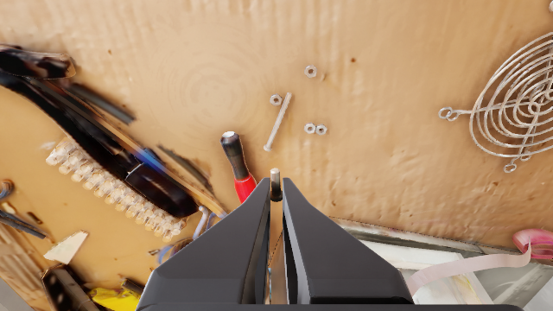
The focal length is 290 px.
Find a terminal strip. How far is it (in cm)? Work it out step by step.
Position in the image: (91, 174)
Opposite edges: (54, 148), (180, 231)
Size in pixels = √((180 - 54)² + (231 - 148)²) = 151 px
Actual size ≈ 10.1 cm
Distance = focal length · actual size / size in pixels = 290 · 10.1 / 151 = 19.4 cm
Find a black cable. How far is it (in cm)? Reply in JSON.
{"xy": [38, 82], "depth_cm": 16.8}
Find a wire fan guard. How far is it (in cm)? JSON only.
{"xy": [479, 146], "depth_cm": 19.4}
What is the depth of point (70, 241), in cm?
25.0
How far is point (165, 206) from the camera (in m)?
0.220
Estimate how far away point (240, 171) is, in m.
0.198
